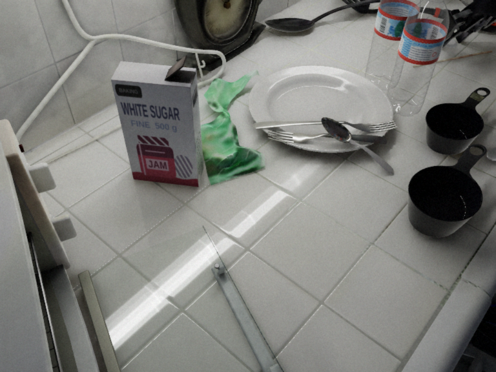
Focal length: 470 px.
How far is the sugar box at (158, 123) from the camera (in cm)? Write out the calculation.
Real size ≈ 10.0 cm
Edge pixels: (121, 126), (200, 120)
Size in the image = √((200 − 121)² + (126 − 120)²) = 79 px
Distance = focal length × real size ÷ size in the image = 470 × 10.0 ÷ 79 = 59.5 cm
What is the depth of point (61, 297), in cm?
48.9
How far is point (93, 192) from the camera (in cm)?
64.4
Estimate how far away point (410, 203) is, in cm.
58.5
